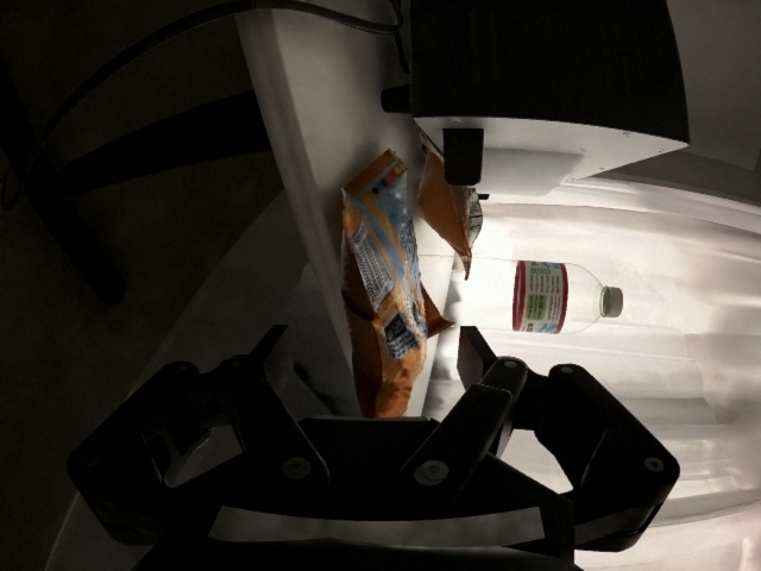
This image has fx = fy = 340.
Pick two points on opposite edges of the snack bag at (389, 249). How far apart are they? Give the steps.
True size ≈ 12.1 cm
Edge pixels: (376, 159), (410, 394)
Apparent size = √((410 − 376)² + (394 − 159)²) = 237 px
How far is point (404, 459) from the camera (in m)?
0.066
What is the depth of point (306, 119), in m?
0.122
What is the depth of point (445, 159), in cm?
21.4
